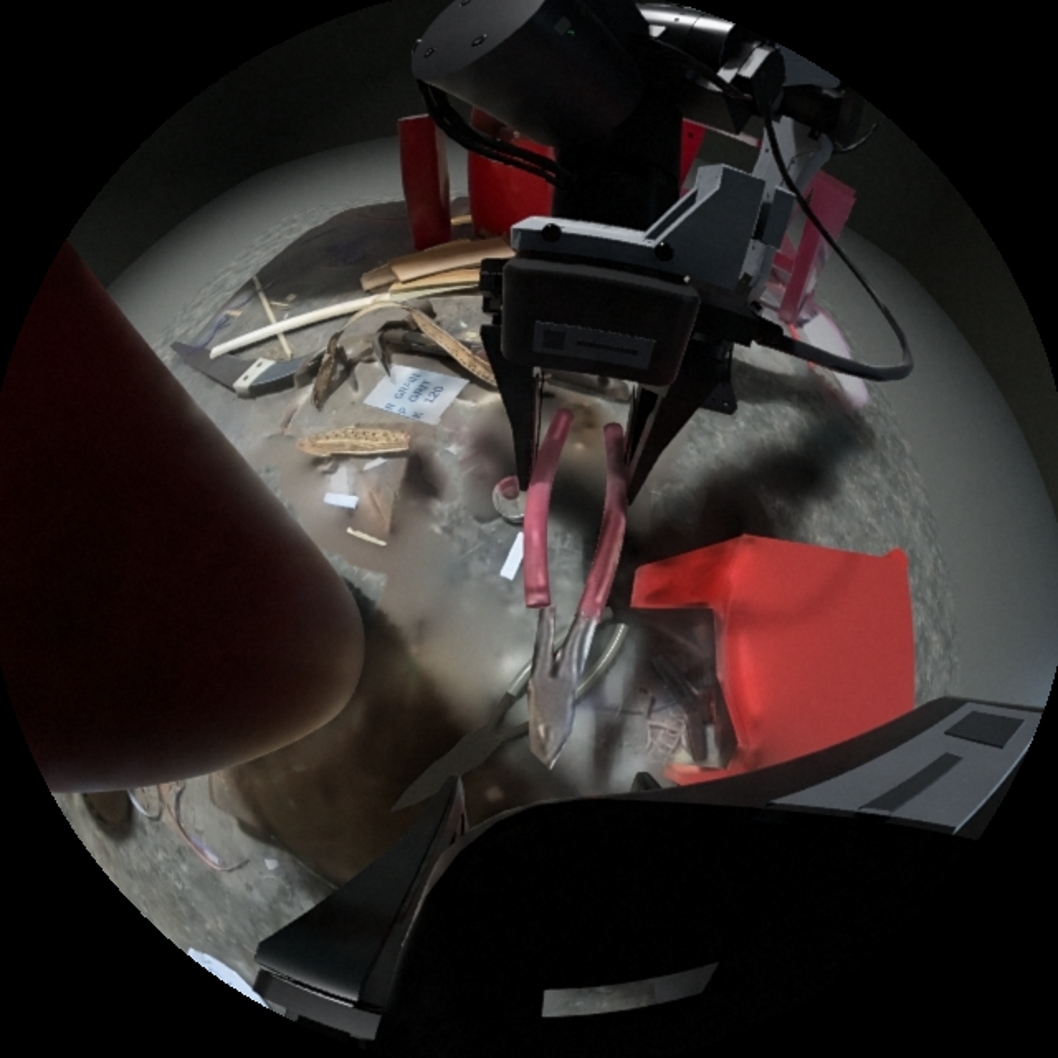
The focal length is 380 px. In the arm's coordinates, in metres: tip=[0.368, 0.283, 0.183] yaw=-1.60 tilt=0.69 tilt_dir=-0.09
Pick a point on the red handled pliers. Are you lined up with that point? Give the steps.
Red handled pliers: pixel (552, 681)
Spot straight below the gripper: (526, 729)
Error right in the picture ≈ 0.006 m
Error up in the picture ≈ 0.036 m
Picture right, in the arm's axes = (cos(yaw), sin(yaw)) = (cos(-1.60), sin(-1.60)) = (-0.029, -1.000)
Picture up, in the arm's axes = (-sin(yaw), cos(yaw)) = (1.000, -0.029)
Move = error right * picture right + error up * picture up = 0.006 * (-0.029, -1.000) + 0.036 * (1.000, -0.029) = (0.036, -0.007) m
New position = tip + move = (0.368, 0.283) + (0.036, -0.007) = (0.404, 0.276) m
Distance to move = sqrt(0.036^2 + (-0.007)^2) = 0.037 m
Lined up (within 0.02 m)? 0.037 >= 0.02, so no
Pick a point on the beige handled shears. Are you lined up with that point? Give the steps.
Beige handled shears: pixel (458, 764)
Spot straight below the gripper: (526, 729)
Error right in the picture ≈ -0.050 m
Error up in the picture ≈ -0.029 m
Picture right, in the arm's axes = (cos(yaw), sin(yaw)) = (cos(-1.60), sin(-1.60)) = (-0.029, -1.000)
Picture up, in the arm's axes = (-sin(yaw), cos(yaw)) = (1.000, -0.029)
Move = error right * picture right + error up * picture up = -0.050 * (-0.029, -1.000) + (-0.029) * (1.000, -0.029) = (-0.028, 0.051) m
New position = tip + move = (0.368, 0.283) + (-0.028, 0.051) = (0.340, 0.334) m
Distance to move = sqrt((-0.028)^2 + 0.051^2) = 0.058 m
Lined up (within 0.02 m)? 0.058 >= 0.02, so no
